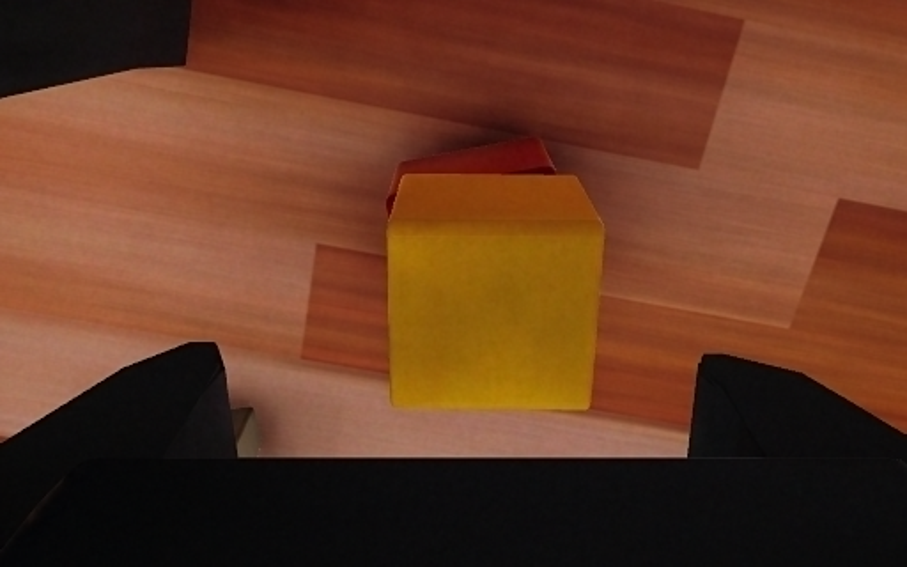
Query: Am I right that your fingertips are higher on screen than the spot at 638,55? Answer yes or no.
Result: no
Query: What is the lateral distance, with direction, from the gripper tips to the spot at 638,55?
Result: 3.5 centimeters right
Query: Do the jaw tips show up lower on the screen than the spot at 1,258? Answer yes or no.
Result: yes
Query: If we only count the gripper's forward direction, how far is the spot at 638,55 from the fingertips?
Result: 7.9 centimeters
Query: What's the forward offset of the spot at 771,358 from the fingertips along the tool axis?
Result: 8.0 centimeters
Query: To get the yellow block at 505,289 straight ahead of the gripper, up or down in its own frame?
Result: up
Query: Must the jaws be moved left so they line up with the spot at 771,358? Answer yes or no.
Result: no
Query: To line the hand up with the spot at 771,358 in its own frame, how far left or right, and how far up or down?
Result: 7.0 centimeters right, then 2.9 centimeters down
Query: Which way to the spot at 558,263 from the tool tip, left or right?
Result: right
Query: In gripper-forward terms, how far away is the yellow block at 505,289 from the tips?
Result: 2.0 centimeters
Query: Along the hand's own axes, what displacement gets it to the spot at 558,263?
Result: 1.3 centimeters right, then 1.4 centimeters up, then 2.0 centimeters forward
